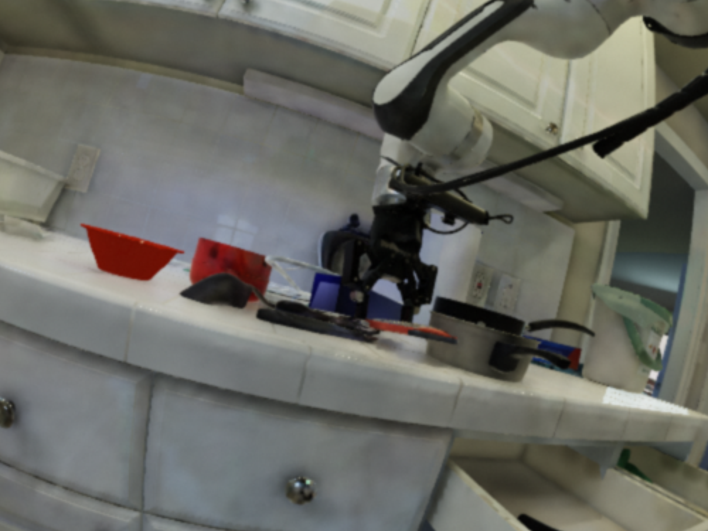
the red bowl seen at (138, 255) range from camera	16.3 inches.
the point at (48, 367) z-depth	10.8 inches.
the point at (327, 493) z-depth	13.4 inches.
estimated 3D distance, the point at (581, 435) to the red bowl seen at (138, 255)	23.4 inches.
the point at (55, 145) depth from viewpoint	31.1 inches.
